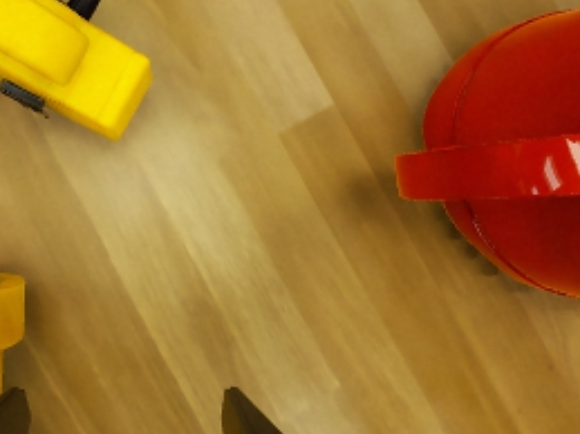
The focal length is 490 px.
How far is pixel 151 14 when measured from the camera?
0.17 metres

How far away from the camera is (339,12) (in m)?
0.20

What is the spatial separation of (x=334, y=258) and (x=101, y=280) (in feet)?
0.30

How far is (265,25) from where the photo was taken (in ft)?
0.63

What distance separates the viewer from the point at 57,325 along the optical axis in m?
0.17

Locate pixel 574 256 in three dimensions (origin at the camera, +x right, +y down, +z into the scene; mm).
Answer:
(80, 9, 178)

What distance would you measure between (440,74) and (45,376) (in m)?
0.20

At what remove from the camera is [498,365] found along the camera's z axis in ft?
0.76

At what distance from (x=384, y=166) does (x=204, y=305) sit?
91 millimetres

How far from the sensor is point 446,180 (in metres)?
0.14

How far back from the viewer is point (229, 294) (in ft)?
0.63

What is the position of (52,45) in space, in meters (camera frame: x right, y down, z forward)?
(-0.067, -0.048, 0.120)

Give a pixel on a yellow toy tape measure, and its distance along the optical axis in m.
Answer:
(25, 63), 0.118 m

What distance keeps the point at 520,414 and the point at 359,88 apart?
144 millimetres

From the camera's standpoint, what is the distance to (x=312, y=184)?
20.2cm
